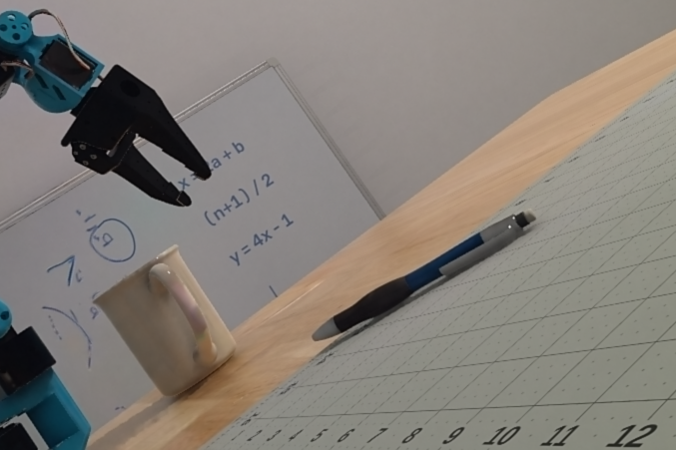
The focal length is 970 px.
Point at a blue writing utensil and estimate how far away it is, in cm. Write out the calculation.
Pixel: (369, 305)
Edges: (312, 339), (534, 212)
Apparent size = sqrt((534 - 312)^2 + (339 - 212)^2) = 256 px
Physical size ≈ 13.6 cm
Distance from the camera = focal length * physical size / apparent size = 970 * 13.6 / 256 = 51.5 cm
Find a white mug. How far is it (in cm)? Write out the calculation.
Pixel: (192, 325)
Edges: (133, 272), (205, 378)
Apparent size = sqrt((205 - 133)^2 + (378 - 272)^2) = 128 px
Physical size ≈ 9.5 cm
Distance from the camera = focal length * physical size / apparent size = 970 * 9.5 / 128 = 72.0 cm
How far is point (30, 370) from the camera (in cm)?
59.1
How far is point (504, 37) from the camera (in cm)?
212.0
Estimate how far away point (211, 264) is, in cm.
175.7
